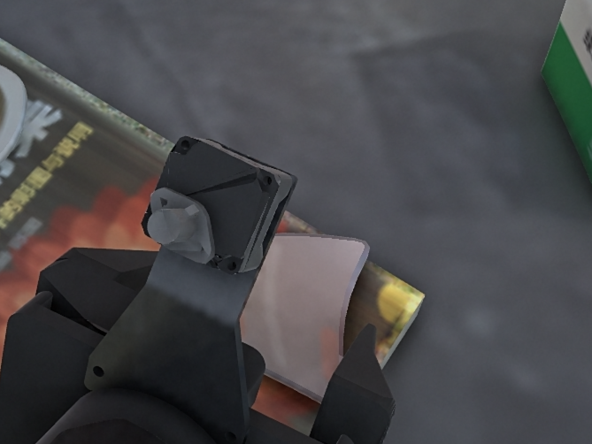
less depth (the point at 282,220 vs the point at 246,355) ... The point at 246,355
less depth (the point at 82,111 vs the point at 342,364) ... The point at 342,364
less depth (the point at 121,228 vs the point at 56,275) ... The point at 56,275
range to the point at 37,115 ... 42.5 cm
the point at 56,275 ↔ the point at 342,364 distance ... 8.7 cm
